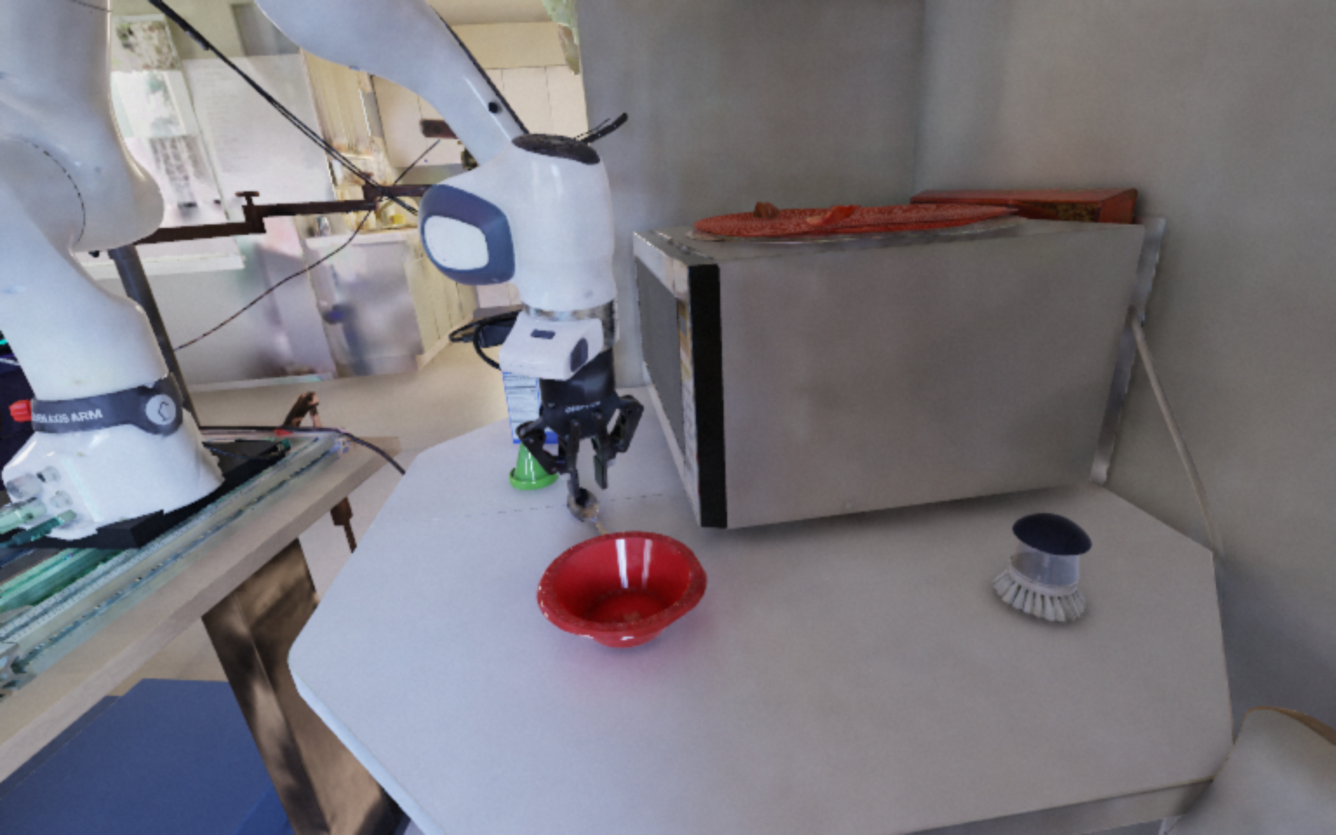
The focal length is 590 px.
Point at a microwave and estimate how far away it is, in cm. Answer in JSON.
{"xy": [966, 367], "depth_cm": 60.0}
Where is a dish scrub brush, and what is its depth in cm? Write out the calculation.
Position in the image: (1044, 573)
Edges: (1035, 615), (1050, 553)
Apparent size = sqrt((1050 - 1035)^2 + (615 - 553)^2) = 64 px
Real size: about 5.8 cm
Depth = focal length * real size / apparent size = 590 * 5.8 / 64 = 53.5 cm
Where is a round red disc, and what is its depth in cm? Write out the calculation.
Position in the image: (717, 228)
Edges: (697, 229), (989, 205)
Apparent size = sqrt((989 - 697)^2 + (229 - 205)^2) = 293 px
Real size: about 39.0 cm
Depth = focal length * real size / apparent size = 590 * 39.0 / 293 = 78.5 cm
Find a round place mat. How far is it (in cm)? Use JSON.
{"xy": [968, 228], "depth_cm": 58.1}
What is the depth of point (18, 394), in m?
0.783
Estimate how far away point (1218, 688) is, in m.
0.437
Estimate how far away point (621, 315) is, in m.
1.124
